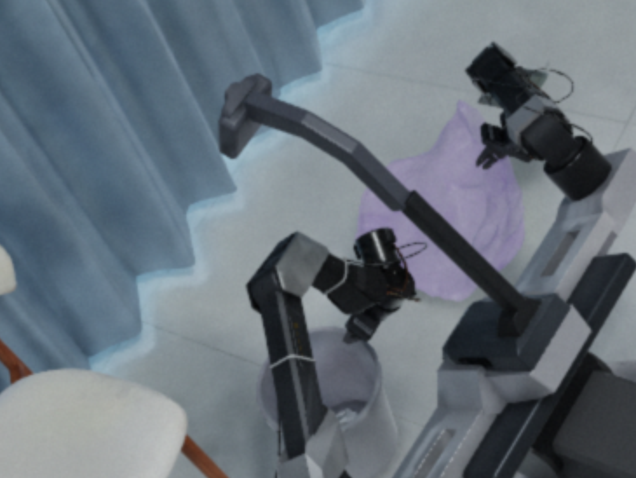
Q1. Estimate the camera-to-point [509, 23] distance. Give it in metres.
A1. About 2.85m.

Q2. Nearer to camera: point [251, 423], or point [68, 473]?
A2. Point [68, 473].

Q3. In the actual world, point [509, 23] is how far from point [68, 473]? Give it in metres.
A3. About 1.54m.

